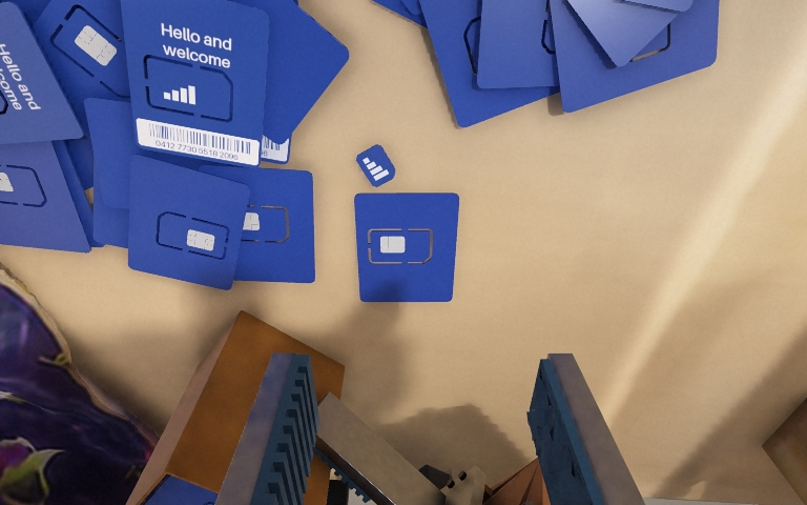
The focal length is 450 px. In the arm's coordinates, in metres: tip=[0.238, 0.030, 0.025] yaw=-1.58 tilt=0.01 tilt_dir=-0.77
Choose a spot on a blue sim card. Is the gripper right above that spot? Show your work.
Blue sim card: pixel (434, 205)
Where the gripper would land: (413, 221)
Gap right in the picture ≈ 0.009 m
Gap up in the picture ≈ 0.008 m
Picture right, in the arm's axes = (cos(yaw), sin(yaw)) = (cos(-1.58), sin(-1.58)) = (-0.009, -1.000)
Picture up, in the arm's axes = (-sin(yaw), cos(yaw)) = (1.000, -0.009)
Move = gap right × picture right + gap up × picture up = 0.009 × (-0.009, -1.000) + 0.008 × (1.000, -0.009) = (0.008, -0.009) m
New position = tip + move = (0.238, 0.030) + (0.008, -0.009) = (0.246, 0.021) m
Length of the move = √(0.008² + (-0.009)²) = 0.012 m
Lined up (within 0.02 m)? 0.012 < 0.02, so yes
